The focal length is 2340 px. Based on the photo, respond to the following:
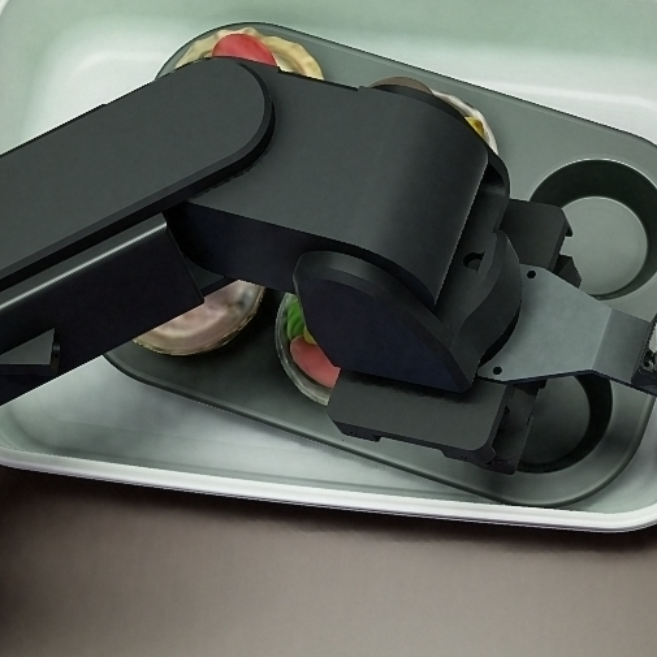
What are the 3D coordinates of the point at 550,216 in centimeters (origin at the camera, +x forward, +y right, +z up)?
(87.3, 8.3, 4.2)

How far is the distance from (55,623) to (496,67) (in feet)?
1.086

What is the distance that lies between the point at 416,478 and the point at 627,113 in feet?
0.656

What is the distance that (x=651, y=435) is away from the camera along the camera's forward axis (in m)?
1.059

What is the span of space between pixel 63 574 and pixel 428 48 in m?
0.299

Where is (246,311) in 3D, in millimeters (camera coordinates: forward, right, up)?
(1040, -36, 8)

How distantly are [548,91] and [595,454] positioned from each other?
0.184 meters

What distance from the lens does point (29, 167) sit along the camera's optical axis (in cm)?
78.4

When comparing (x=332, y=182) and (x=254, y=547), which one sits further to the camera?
(x=254, y=547)

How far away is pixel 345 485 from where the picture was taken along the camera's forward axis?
3.477ft

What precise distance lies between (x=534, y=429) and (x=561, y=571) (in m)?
0.065

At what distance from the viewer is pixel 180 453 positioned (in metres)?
1.074

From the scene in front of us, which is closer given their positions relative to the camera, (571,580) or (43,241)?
(43,241)

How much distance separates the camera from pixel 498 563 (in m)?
1.053

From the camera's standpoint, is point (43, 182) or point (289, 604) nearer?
point (43, 182)

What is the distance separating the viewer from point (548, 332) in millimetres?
848

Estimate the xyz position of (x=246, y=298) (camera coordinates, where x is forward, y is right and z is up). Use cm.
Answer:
(103.9, -3.6, 1.3)

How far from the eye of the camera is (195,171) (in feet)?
2.535

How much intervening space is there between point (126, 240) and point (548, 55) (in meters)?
0.376

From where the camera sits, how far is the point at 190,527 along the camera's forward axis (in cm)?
106.9

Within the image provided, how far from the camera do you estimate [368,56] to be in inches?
42.86
